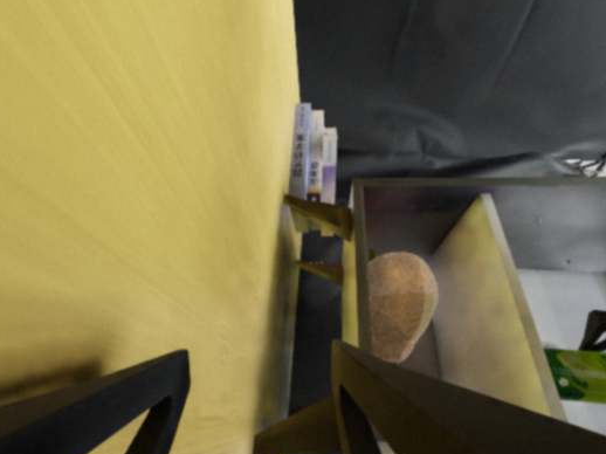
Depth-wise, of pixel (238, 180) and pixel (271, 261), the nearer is pixel (238, 180).
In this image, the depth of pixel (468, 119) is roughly 115.8 centimetres.
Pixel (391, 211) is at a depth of 49.4 centimetres.
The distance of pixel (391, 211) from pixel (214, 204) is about 37.8 centimetres.
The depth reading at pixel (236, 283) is 23.0 centimetres.
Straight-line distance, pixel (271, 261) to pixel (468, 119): 114.8 centimetres.
